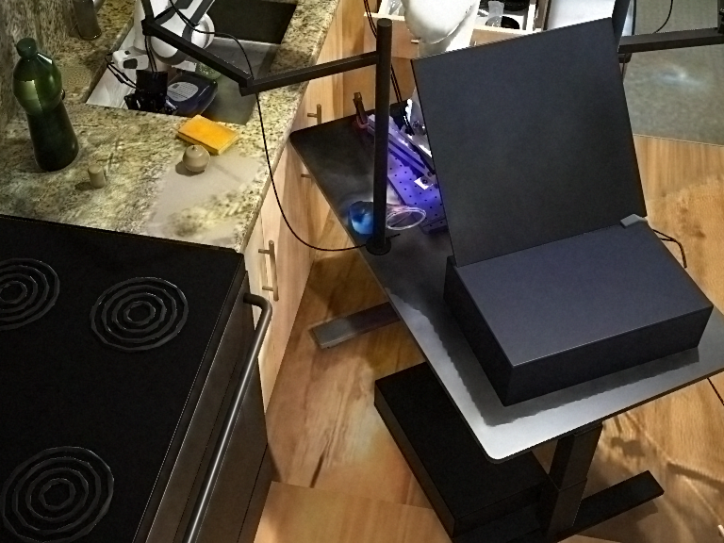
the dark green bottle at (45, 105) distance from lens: 6.5 feet
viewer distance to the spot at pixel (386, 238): 6.9 feet
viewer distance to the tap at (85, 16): 7.8 feet
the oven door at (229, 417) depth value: 5.7 feet
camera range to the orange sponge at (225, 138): 7.0 feet
